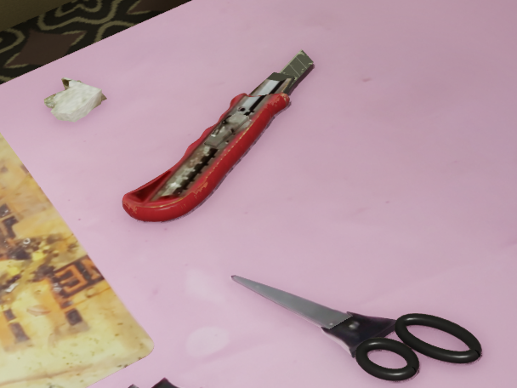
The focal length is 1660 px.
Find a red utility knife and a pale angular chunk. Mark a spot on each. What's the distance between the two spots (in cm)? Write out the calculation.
Red utility knife: at (167, 191), depth ≈ 115.1 cm
Pale angular chunk: at (70, 109), depth ≈ 125.3 cm
Offset in the image plane ≈ 9.6 cm
Depth offset = 125.3 - 115.1 = 10.2 cm
Straight-line distance = √(offset in the image plane² + depth offset²) = √(9.6² + 10.2²) = 14.0 cm
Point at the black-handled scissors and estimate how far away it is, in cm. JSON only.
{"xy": [370, 332], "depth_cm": 101.6}
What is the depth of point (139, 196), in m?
1.153
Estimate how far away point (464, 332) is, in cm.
99.9
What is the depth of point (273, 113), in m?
1.208
